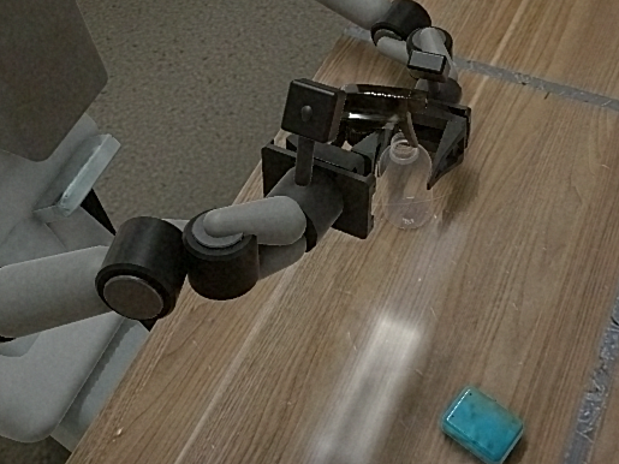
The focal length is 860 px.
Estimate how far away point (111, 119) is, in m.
2.424
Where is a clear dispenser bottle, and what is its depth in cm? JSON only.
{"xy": [411, 173], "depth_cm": 95.7}
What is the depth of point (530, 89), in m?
1.144
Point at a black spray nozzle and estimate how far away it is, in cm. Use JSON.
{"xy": [369, 117], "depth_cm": 76.2}
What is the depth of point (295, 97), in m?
0.670
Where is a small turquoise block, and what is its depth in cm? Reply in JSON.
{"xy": [495, 424], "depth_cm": 85.0}
